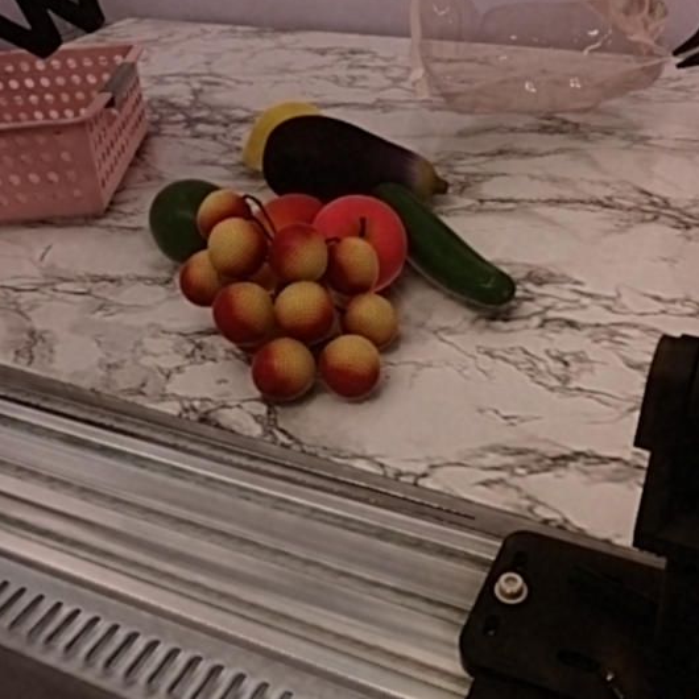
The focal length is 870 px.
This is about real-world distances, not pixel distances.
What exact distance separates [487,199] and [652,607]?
1.394 feet

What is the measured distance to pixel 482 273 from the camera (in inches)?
21.03

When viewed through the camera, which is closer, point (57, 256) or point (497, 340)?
point (497, 340)

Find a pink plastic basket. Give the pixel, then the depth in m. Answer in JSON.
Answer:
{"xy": [89, 148], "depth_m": 0.692}

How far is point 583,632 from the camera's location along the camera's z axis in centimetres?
33.3

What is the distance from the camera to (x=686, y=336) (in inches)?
10.92

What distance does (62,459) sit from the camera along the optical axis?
0.484 metres

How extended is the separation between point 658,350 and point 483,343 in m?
0.255

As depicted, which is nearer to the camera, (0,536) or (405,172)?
(0,536)

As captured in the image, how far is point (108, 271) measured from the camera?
0.650 meters

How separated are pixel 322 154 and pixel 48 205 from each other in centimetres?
23.2

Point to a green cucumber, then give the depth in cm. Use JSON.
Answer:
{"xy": [433, 248], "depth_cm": 57.1}

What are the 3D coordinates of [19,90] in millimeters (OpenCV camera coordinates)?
(-317, -250, 861)

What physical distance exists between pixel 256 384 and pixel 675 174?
1.344 feet

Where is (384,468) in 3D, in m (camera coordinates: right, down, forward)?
(0.018, 0.061, 0.450)

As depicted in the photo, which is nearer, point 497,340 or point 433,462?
point 433,462

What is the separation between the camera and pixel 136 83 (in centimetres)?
83.3

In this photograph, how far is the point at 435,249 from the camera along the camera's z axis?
569mm

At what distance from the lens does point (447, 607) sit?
385 millimetres
